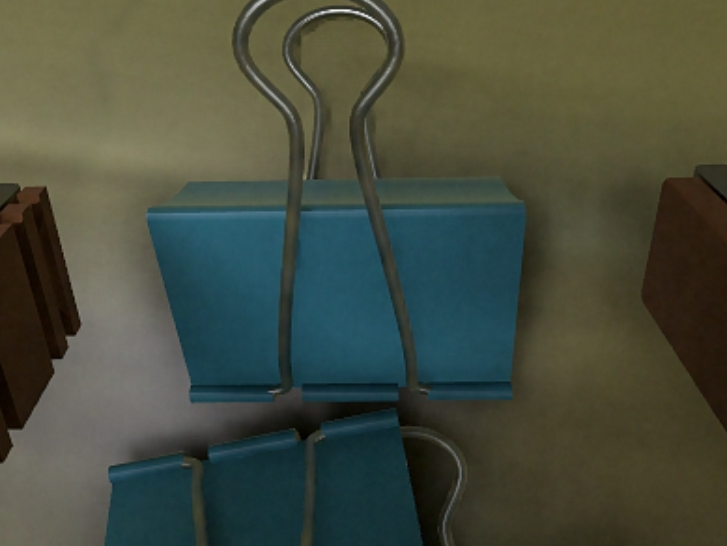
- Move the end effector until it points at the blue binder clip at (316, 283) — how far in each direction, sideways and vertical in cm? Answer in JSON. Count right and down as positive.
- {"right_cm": -0.5, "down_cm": 1.0}
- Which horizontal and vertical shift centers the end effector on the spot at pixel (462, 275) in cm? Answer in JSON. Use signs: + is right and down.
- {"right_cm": 1.3, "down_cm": 0.9}
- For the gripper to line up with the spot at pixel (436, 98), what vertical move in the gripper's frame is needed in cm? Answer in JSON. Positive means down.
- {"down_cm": -0.4}
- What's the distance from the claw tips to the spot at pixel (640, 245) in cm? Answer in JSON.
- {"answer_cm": 4.9}
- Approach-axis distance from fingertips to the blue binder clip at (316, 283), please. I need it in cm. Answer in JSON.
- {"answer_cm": 1.0}
